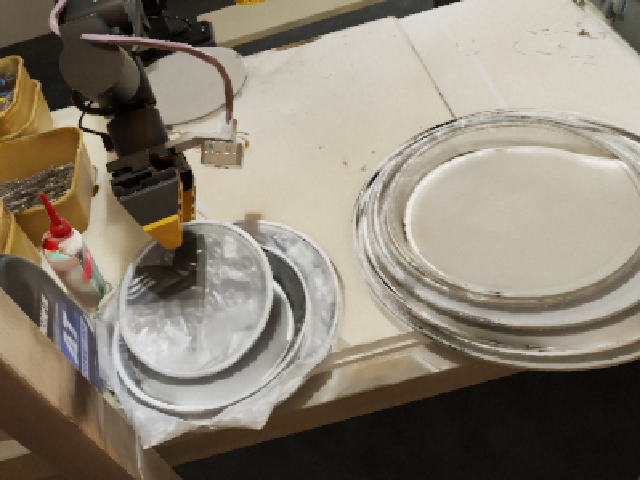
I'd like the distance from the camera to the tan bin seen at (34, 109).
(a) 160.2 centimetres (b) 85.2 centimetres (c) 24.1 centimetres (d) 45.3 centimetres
b
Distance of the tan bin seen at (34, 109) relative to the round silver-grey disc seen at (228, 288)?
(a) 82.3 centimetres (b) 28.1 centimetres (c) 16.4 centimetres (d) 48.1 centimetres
d
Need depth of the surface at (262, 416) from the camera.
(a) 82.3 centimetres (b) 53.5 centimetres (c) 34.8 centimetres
b
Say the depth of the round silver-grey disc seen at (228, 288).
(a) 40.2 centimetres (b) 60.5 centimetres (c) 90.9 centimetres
b
